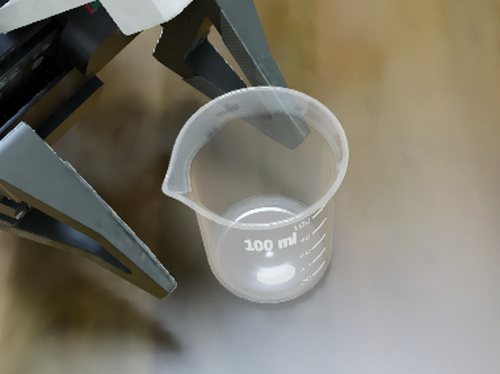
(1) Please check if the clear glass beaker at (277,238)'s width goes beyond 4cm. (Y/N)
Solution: Y
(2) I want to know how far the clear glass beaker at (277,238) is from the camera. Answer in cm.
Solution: 25.3cm
